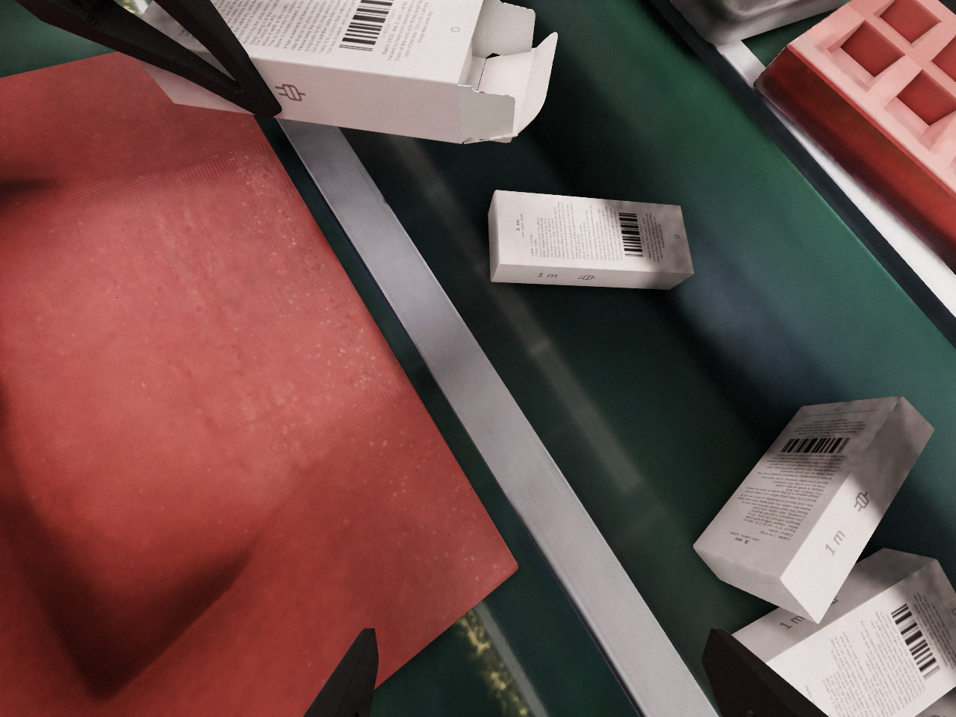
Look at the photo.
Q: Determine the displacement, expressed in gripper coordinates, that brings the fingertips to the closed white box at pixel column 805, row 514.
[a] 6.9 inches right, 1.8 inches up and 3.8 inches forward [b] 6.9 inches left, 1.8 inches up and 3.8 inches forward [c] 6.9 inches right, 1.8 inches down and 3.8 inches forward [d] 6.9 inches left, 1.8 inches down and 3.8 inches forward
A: c
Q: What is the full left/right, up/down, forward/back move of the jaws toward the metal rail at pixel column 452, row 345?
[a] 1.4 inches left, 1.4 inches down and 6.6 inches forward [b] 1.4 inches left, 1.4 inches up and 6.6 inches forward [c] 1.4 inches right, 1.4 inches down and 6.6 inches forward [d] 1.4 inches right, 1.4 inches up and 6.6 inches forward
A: b
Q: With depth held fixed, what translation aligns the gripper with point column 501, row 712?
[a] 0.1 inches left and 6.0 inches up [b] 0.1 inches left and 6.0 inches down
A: b
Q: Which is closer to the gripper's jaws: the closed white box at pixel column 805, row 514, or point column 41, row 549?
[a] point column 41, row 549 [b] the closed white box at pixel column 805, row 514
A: b
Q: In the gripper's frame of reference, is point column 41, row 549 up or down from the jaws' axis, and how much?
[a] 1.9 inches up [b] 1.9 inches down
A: b
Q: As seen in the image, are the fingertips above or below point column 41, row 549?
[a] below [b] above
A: a
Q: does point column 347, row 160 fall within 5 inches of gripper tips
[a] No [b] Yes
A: a
